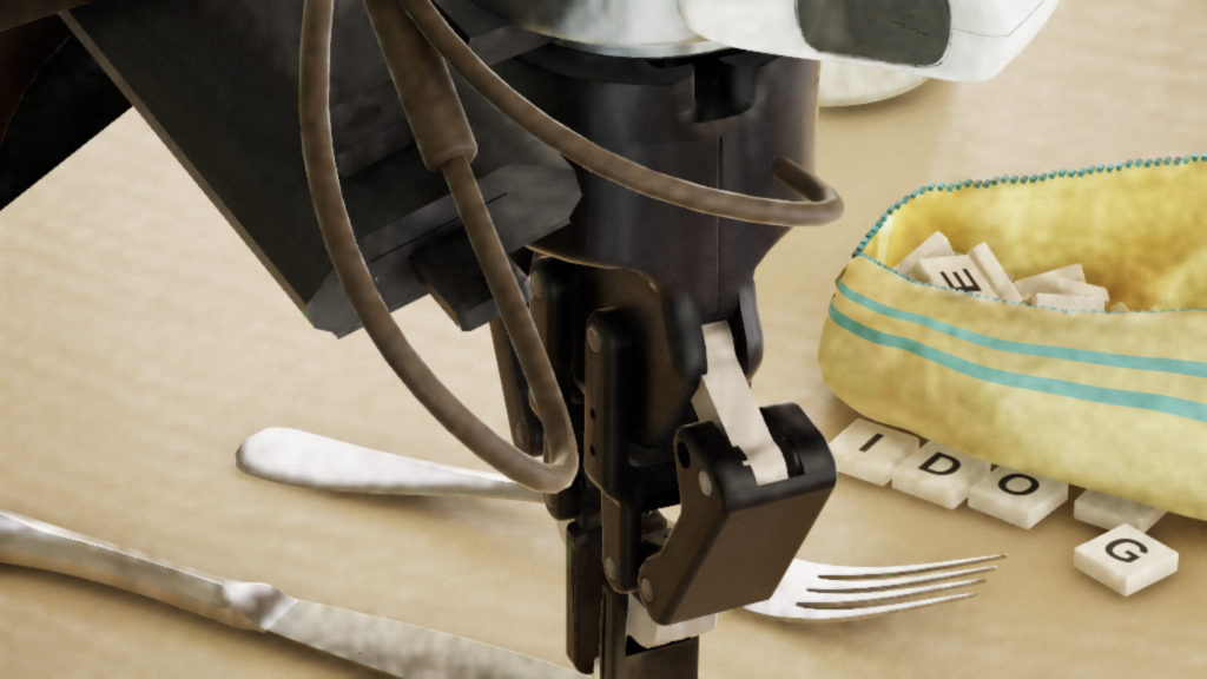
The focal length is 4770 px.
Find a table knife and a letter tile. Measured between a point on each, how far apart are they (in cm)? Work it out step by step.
Table knife: at (423, 661), depth ≈ 115.3 cm
Letter tile: at (1120, 569), depth ≈ 118.5 cm
Difference in the image plane ≈ 17.3 cm
Depth difference = 118.5 − 115.3 = 3.2 cm
Distance = √(difference in the image plane² + depth difference²) = √(17.3² + 3.2²) = 17.6 cm
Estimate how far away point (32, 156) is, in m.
2.317
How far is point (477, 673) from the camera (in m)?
1.150
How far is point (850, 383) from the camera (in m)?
1.240
